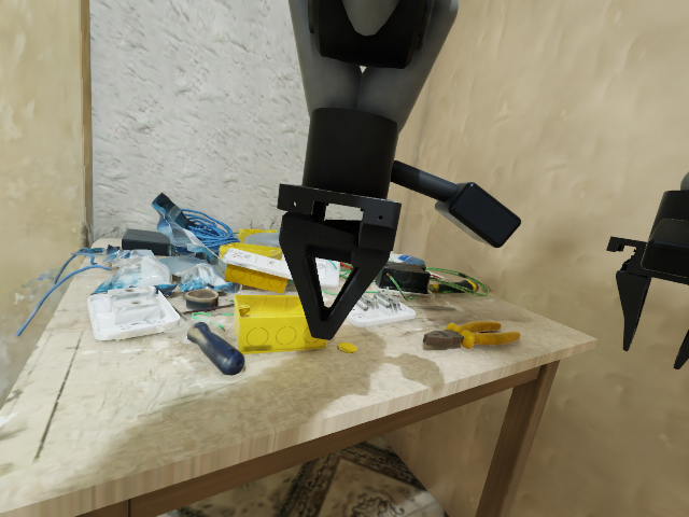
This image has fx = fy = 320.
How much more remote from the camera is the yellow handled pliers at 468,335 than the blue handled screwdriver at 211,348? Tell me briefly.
Around 0.119m, I think.
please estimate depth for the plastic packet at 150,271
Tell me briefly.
Estimated at 0.475m.
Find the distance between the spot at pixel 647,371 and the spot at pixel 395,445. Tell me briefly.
I get 0.864m.
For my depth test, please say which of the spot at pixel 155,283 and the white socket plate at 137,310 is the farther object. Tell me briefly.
My answer is the spot at pixel 155,283.
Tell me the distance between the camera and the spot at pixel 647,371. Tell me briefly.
The spot at pixel 647,371 sits about 0.603m away.
